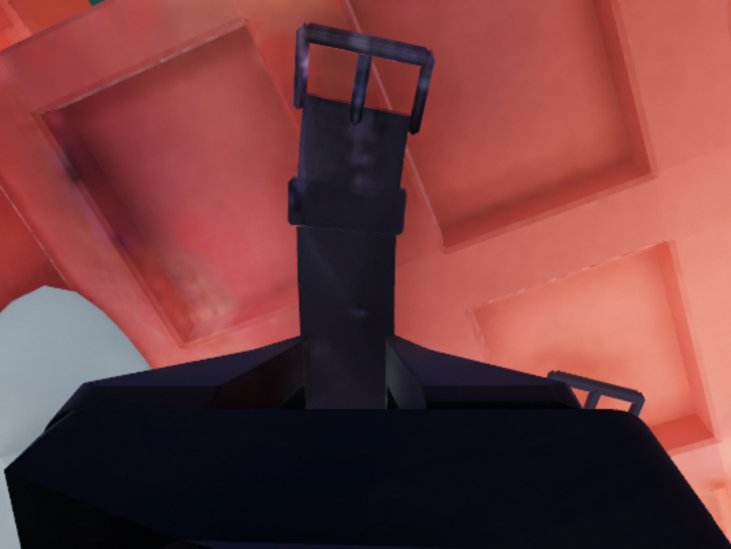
If you stretched a string from the black watch at x=361, y=172 straight to the spot at pixel x=129, y=386, how long would it be?
Options: 6.9 centimeters | 3.2 centimeters
6.9 centimeters

How far from the camera would you say the black watch at x=361, y=172 is?
Options: 9.0 centimeters | 12.9 centimeters
12.9 centimeters

depth check: the spot at pixel x=541, y=249 beyond the spot at pixel x=129, y=386?
Options: Yes | No
Yes

